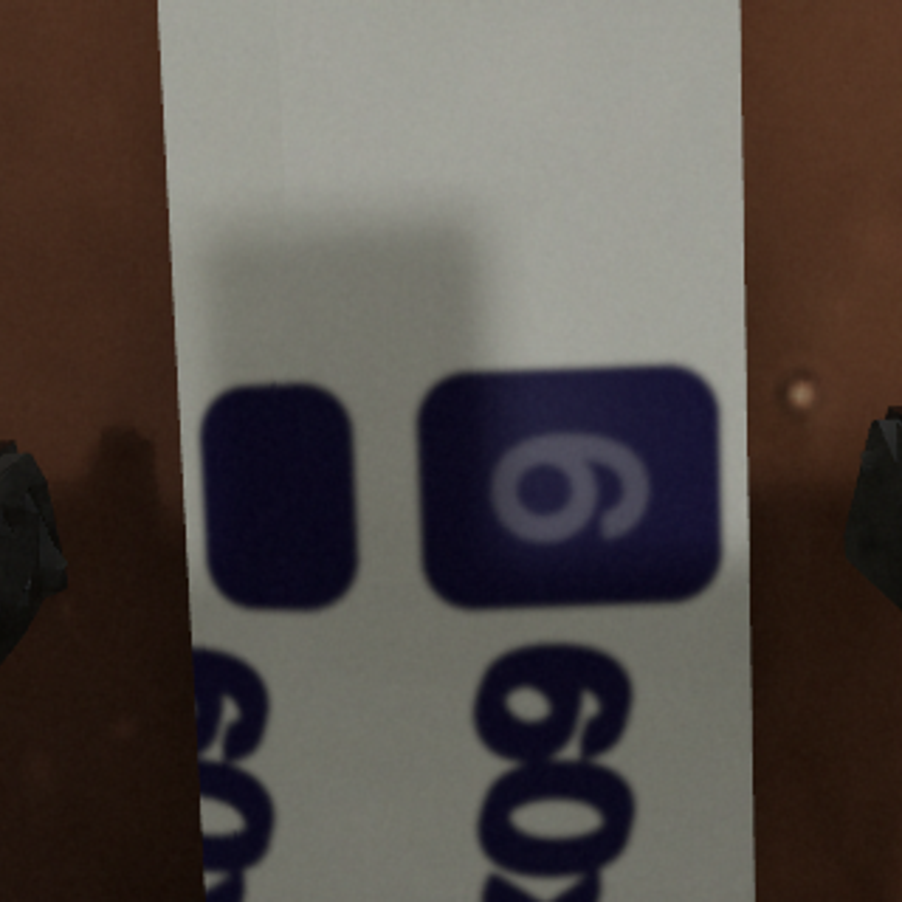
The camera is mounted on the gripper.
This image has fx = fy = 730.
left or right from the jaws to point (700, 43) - right
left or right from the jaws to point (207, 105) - left
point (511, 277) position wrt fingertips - right by 0.5 cm, then up by 2.0 cm, then forward by 0.7 cm
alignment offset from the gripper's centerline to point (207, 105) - left by 2.3 cm, then up by 3.5 cm
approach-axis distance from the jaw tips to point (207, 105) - 1.5 cm
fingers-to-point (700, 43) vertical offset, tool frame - up by 4.1 cm
